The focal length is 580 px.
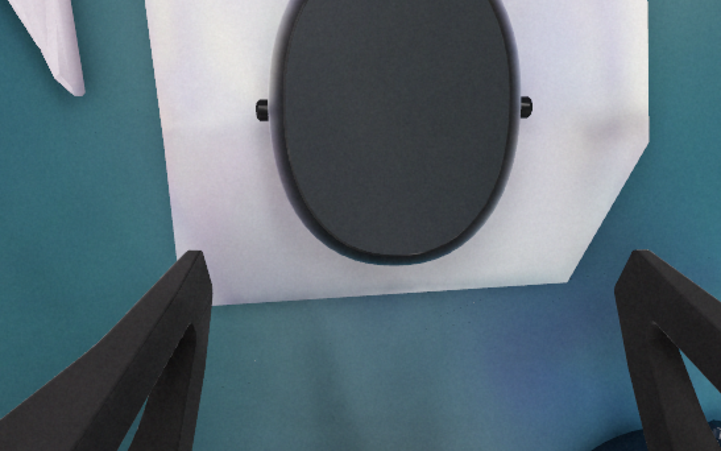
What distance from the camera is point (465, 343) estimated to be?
0.647ft

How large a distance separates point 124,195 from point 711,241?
0.632ft

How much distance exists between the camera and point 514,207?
18.6 cm

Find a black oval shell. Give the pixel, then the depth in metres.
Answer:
(382, 172), 0.159 metres

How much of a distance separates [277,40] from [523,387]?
0.14 metres

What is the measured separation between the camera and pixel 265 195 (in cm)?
18.5

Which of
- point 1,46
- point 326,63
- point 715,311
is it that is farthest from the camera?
point 1,46

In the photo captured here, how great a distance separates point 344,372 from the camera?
199mm

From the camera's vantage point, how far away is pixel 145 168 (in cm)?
18.5

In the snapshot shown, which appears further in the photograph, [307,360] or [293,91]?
[307,360]

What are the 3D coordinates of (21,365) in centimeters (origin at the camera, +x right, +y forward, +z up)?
(-11.7, 19.9, -4.8)

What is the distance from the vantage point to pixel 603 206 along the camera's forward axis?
0.19m

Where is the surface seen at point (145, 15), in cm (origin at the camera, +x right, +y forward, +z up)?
(-6.6, 17.6, 6.5)

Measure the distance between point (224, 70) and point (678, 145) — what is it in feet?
0.48

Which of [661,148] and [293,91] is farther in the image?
[661,148]

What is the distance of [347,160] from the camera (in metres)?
0.16

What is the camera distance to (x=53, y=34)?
17.0cm
